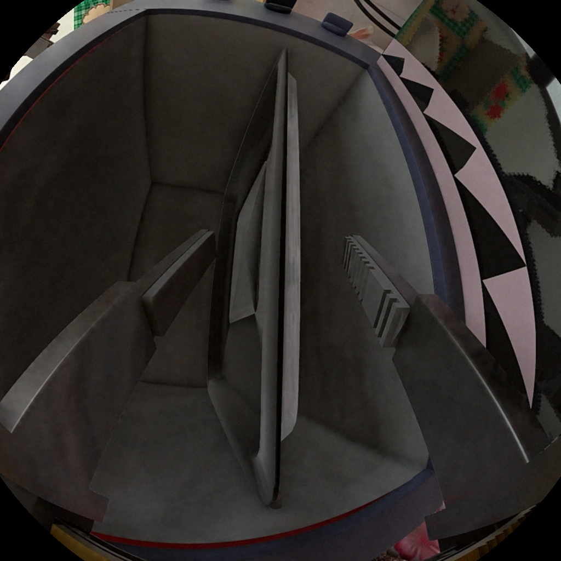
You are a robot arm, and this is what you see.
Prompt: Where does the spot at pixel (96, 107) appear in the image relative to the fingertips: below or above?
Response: Above.

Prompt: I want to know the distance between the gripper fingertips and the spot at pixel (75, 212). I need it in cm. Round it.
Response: Roughly 16 centimeters.

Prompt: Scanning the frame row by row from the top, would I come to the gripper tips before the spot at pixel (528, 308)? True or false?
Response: True.

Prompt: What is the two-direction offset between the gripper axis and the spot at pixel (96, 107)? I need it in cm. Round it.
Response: Left 13 centimeters, up 10 centimeters.

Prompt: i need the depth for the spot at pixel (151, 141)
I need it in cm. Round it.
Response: Roughly 24 centimeters.

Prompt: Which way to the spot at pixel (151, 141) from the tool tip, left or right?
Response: Left.

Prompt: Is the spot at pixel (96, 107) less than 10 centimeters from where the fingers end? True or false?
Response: False.

